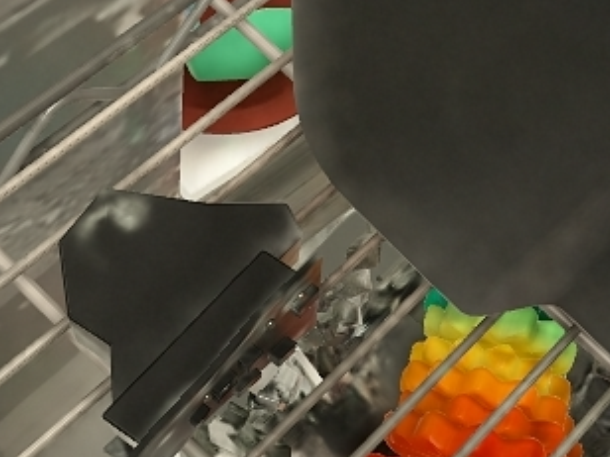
**whats closer to the camera the surface at <371, 16> or the surface at <531, 62>**
The surface at <531, 62>

**whats closer to the camera the surface at <458, 97> or the surface at <597, 12>**
The surface at <597, 12>

**whats closer to the camera the surface at <222, 125> or the surface at <226, 293>**
The surface at <226, 293>

**In this picture, how far from the camera is the surface at <535, 95>? (Unit: millimeters)**
Roughly 202 mm

**Distance from the surface at <371, 16> to the surface at <222, 125>? (Unit: millimeters)**
Roughly 361 mm

**Could you tell me how far apart the surface at <458, 97> and the surface at <597, 12> really are? (Unit: millimeters)**
Roughly 55 mm

